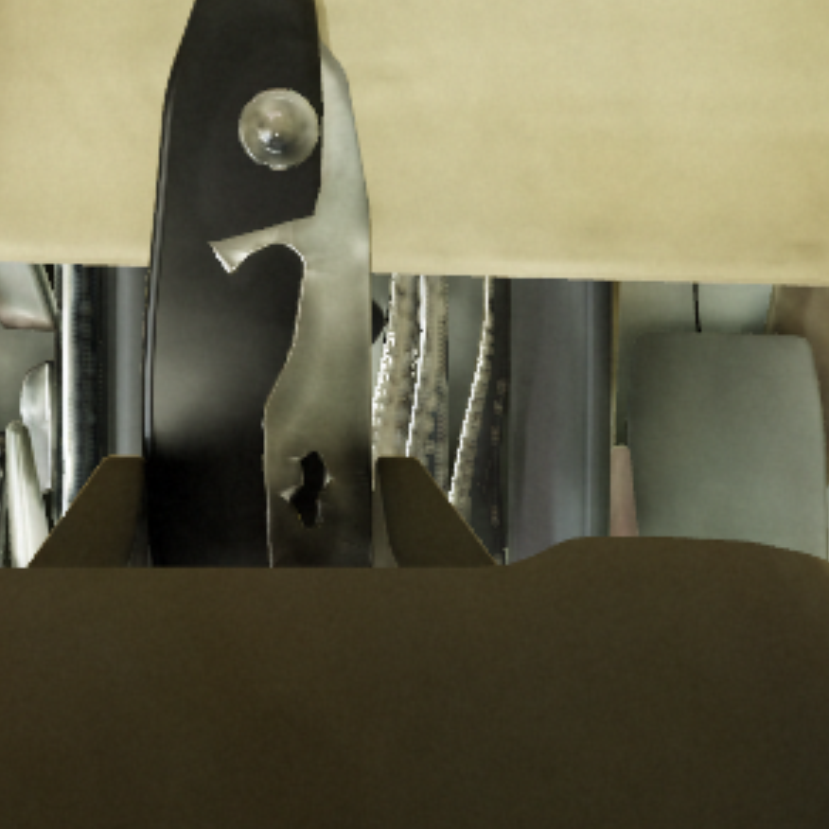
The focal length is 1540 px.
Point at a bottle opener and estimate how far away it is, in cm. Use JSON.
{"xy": [228, 353], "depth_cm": 15.0}
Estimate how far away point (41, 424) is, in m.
0.403
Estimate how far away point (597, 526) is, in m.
0.372
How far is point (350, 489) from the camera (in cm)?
14.9
